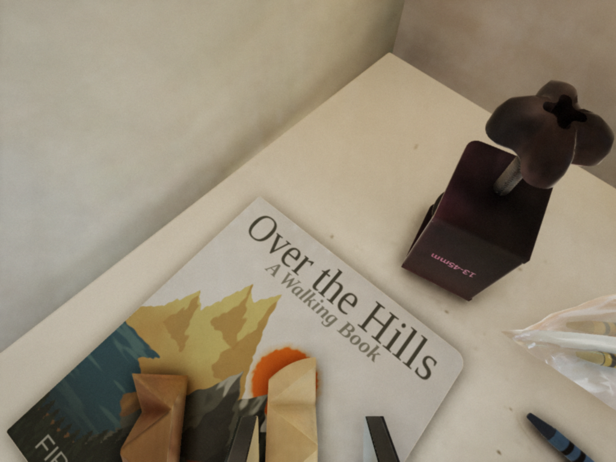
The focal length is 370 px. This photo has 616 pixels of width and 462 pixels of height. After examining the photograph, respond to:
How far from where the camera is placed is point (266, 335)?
0.203 m

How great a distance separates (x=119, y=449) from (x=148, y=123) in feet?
0.530

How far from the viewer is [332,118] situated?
297 mm

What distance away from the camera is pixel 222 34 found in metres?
0.189

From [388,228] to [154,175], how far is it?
15.3 centimetres

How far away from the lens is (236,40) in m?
0.198

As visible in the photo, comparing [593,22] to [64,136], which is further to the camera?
[593,22]

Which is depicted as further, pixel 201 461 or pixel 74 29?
pixel 201 461

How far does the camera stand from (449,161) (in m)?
0.278

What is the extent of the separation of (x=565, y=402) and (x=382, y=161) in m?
0.186

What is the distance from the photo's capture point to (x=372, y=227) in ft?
0.829

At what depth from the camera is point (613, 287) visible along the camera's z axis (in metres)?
0.235

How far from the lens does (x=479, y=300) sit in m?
0.230

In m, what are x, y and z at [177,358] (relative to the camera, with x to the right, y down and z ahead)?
(-0.070, 0.068, 0.197)

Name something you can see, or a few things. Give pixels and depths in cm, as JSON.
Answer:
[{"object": "brown block", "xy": [161, 399], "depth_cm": 16.9}, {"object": "dark blue drawing utensil", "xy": [568, 448], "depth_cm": 18.8}, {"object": "light wooden block", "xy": [296, 432], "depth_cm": 16.2}]

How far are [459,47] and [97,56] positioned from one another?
0.862 feet

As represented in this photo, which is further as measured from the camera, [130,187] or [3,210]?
[130,187]

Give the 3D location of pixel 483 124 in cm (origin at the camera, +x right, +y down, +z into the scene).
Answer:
(14.0, -8.6, 29.5)
